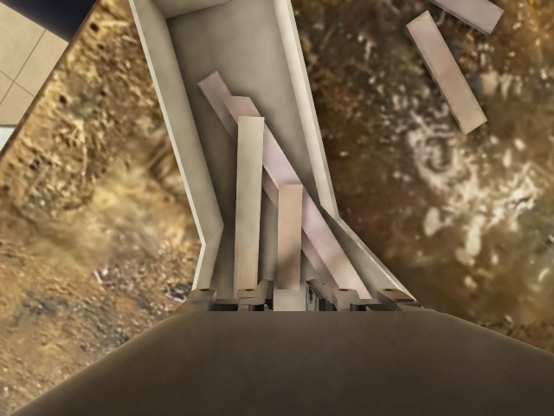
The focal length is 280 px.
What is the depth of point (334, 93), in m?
0.182
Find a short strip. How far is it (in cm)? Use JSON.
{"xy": [466, 110], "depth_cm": 18.0}
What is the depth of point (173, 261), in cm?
19.9
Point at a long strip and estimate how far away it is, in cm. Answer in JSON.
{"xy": [249, 153], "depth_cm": 17.6}
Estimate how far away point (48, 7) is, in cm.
42.8
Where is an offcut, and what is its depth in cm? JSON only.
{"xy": [290, 206], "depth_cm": 18.0}
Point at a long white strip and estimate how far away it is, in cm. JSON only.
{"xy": [209, 84], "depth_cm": 17.5}
